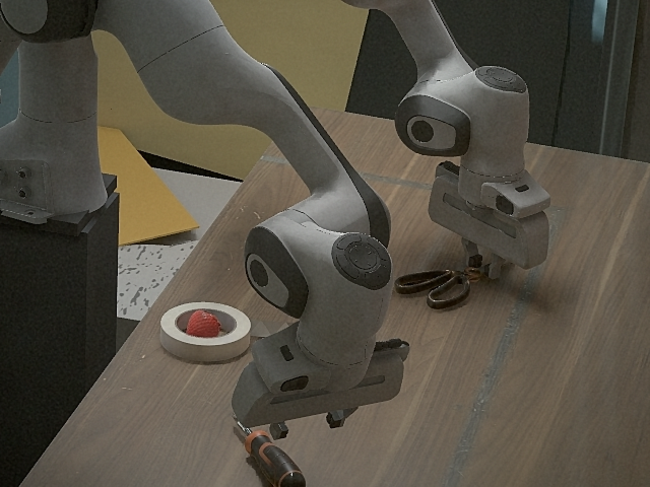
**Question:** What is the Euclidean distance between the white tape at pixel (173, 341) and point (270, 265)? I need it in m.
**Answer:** 0.54 m.

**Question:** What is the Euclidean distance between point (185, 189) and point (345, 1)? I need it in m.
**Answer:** 1.88 m.

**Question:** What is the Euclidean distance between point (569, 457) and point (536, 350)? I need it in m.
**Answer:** 0.27 m.

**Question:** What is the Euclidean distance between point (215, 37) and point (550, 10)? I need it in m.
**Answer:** 2.39 m.

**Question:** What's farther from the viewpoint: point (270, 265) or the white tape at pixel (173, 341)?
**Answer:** The white tape at pixel (173, 341).

